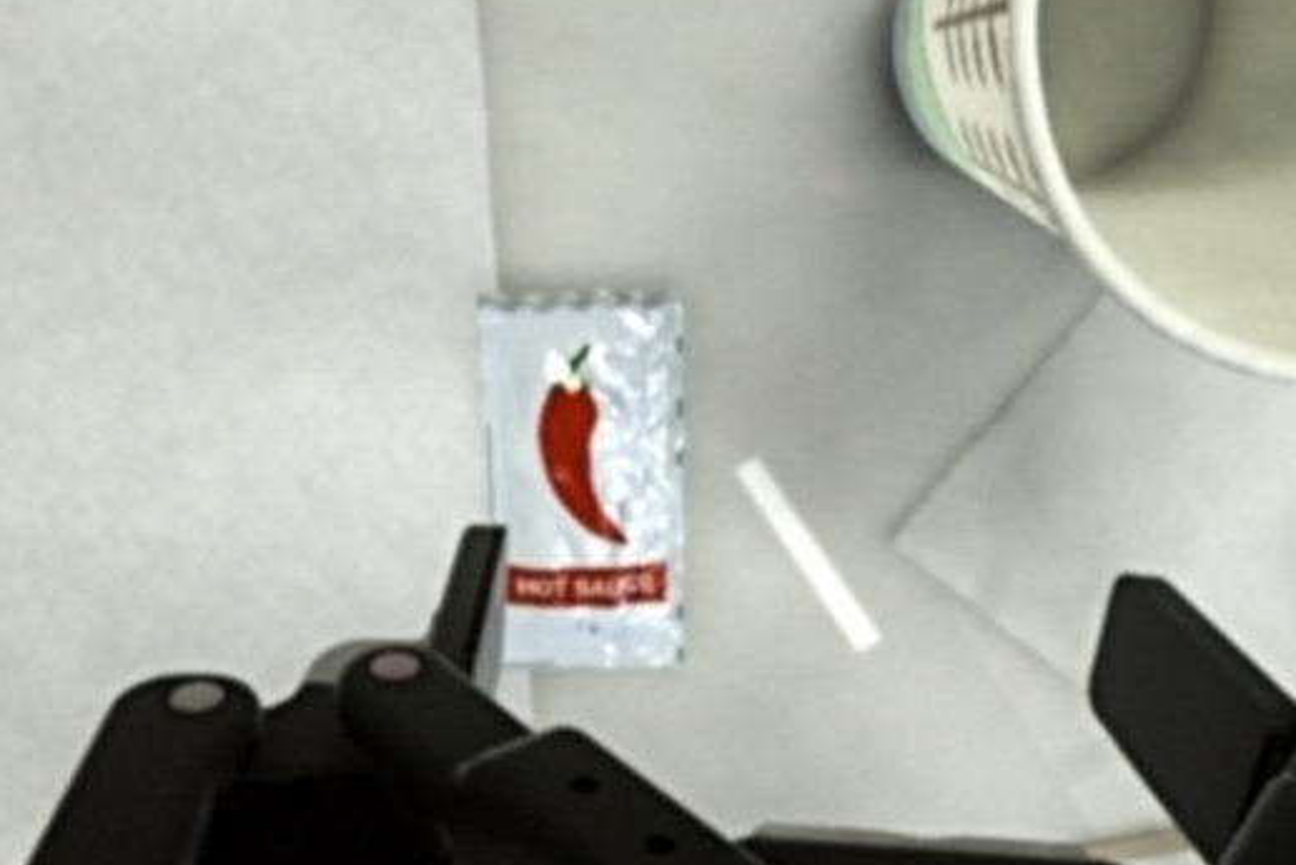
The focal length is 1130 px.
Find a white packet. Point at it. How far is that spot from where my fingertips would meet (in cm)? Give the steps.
Where the fingertips would meet: at (793, 574), depth: about 17.3 cm
White packet: at (570, 490), depth: about 25.1 cm
Ahead = object depth - fingertip depth = 25.1 - 17.3 = 7.8 cm
Right of the fingertips: about -3.6 cm
Down from the fingertips: about -1.1 cm
Total distance = sqrt(ahead^2 + right^2 + down^2) = sqrt(7.8^2 + (-3.6)^2 + (-1.1)^2) = 8.7 cm
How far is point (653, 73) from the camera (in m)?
0.23
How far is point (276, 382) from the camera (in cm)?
24.7
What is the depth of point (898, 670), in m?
0.27
